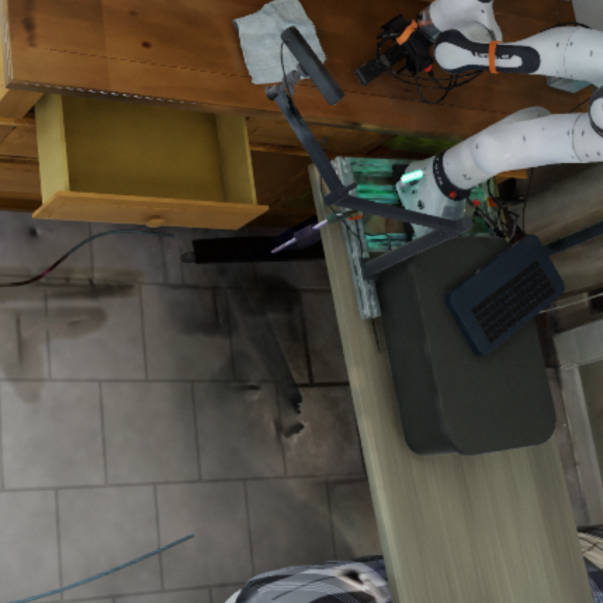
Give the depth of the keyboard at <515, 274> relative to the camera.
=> 2.80 metres
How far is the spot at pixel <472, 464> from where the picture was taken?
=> 2.85 metres
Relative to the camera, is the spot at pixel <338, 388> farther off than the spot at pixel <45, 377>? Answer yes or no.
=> yes
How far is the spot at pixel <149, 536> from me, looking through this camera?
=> 3.14 metres
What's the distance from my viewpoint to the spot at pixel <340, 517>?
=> 3.50 metres
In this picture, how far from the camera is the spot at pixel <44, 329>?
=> 3.13 metres
